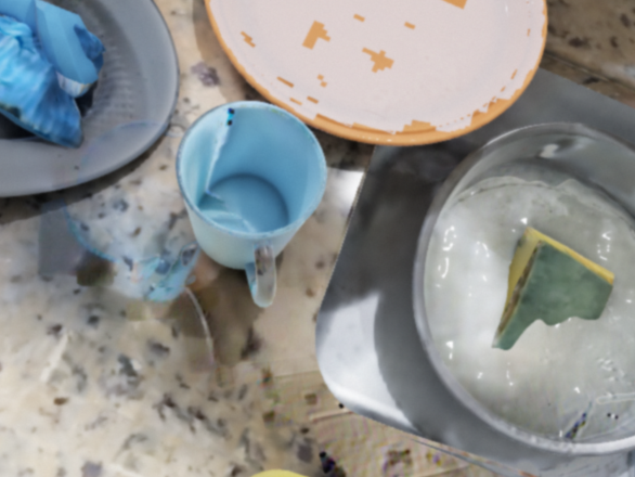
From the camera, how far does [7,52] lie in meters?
0.372

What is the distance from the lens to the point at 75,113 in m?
0.383

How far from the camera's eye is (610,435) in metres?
0.500

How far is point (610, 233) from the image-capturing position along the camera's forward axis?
0.556 meters

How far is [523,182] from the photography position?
0.561 metres

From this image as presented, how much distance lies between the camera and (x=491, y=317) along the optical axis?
0.519 m

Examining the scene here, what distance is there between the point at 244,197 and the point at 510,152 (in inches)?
9.81

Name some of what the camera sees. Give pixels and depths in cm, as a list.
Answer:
- blue cloth (47, 56): 37.0 cm
- light blue mug (232, 208): 40.1 cm

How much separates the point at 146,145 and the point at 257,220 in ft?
0.270

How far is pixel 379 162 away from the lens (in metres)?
0.596

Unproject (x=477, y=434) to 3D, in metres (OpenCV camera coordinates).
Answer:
(0.133, 0.162, 0.535)

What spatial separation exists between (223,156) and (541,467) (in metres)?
0.372

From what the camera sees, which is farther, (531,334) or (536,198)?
(536,198)

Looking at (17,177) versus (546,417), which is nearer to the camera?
(17,177)

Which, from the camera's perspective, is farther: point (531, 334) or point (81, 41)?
point (531, 334)

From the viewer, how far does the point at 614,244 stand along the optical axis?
55.3 cm

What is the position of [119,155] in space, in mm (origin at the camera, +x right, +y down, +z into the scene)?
(-120, -51, 391)

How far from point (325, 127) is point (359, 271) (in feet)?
0.634
